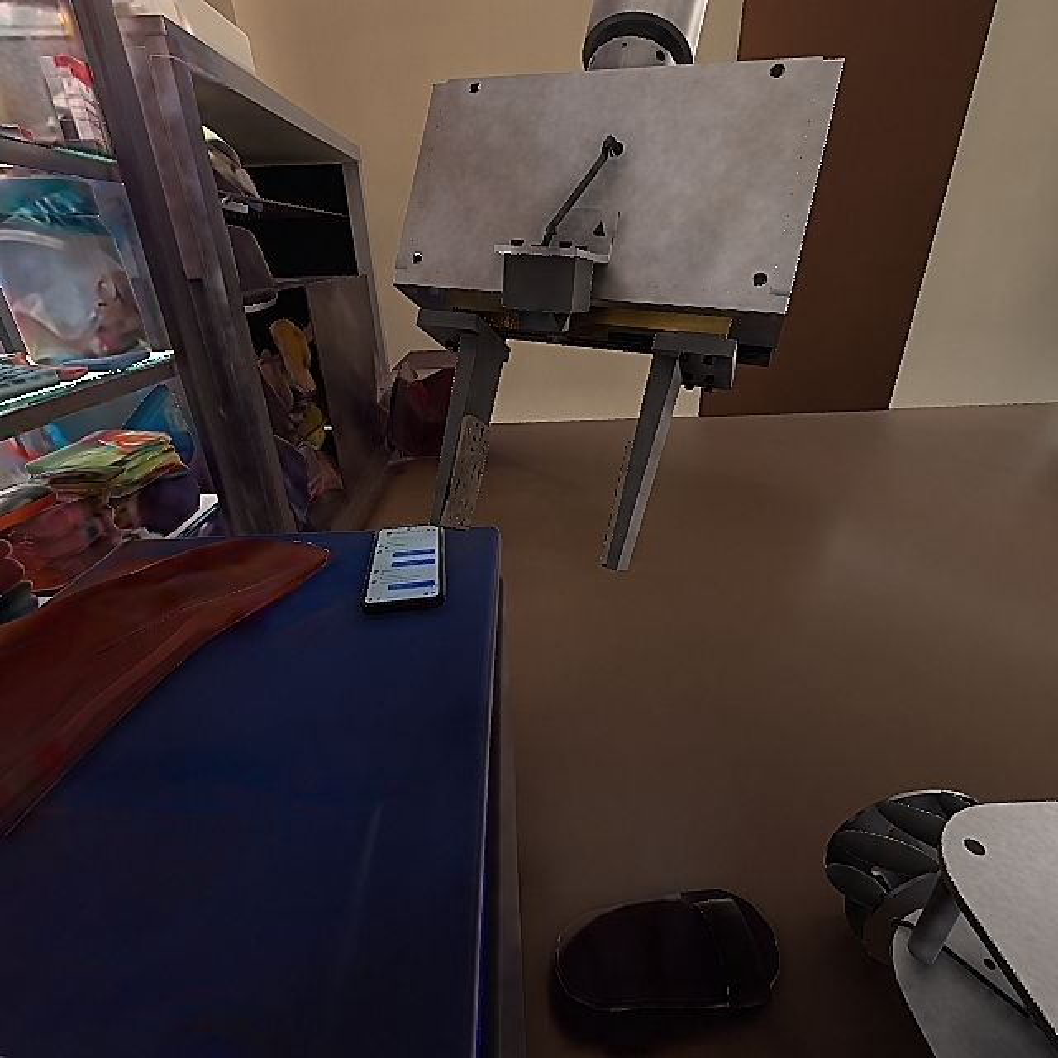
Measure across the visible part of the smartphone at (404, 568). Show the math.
Actual span ~ 8.2 cm
Endpoints: (366, 568), (444, 568)
Span in the image = 444 - 366 = 78 px
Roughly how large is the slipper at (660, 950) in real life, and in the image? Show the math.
Actual span ~ 23.7 cm
Endpoints: (557, 953), (776, 947)
Span in the image = sqrt((776 - 557)**2 + (953 - 947)**2) = 219 px
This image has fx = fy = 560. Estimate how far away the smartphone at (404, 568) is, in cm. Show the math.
Distance = focal length * actual span / span in the image = 560 * 8.2 / 78 = 58.9 cm
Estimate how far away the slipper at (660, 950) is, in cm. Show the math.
Distance = focal length * actual span / span in the image = 560 * 23.7 / 219 = 60.6 cm
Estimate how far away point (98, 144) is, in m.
0.753
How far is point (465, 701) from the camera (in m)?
0.421
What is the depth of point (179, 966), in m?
0.269
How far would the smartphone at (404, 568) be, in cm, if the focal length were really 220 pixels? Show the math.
Distance = focal length * actual span / span in the image = 220 * 8.2 / 78 = 23.1 cm
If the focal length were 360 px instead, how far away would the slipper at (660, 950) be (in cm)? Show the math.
Distance = focal length * actual span / span in the image = 360 * 23.7 / 219 = 39.0 cm
